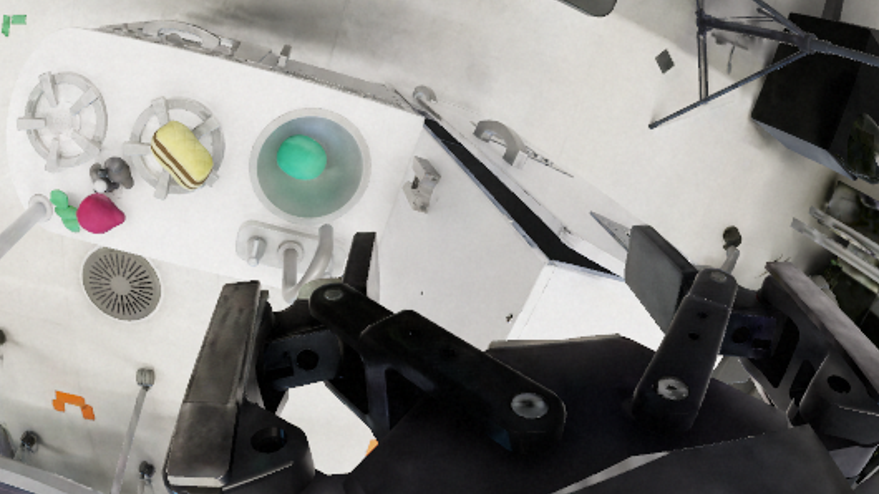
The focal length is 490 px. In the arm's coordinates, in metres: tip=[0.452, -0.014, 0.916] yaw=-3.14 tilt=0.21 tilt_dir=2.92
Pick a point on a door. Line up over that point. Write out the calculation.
Door: at (493, 140)
Spot straight below the gripper: (339, 46)
Offset right in the picture: about 0.147 m
Offset up in the picture: about -0.083 m
Picture right, in the arm's axes = (cos(yaw), sin(yaw)) = (cos(-3.14), sin(-3.14)) = (-1.000, -0.002)
Picture up, in the arm's axes = (-sin(yaw), cos(yaw)) = (0.002, -1.000)
Move = offset right * picture right + offset up * picture up = 0.147 * (-1.000, -0.002) + (-0.083) * (0.002, -1.000) = (-0.147, 0.083) m
Goal = tip + move = (0.452, -0.014) + (-0.147, 0.083) = (0.305, 0.069) m
Length of the move = sqrt((-0.147)^2 + 0.083^2) = 0.169 m
Lined up before the move (within 0.02 m)? 0.169 >= 0.02, so no
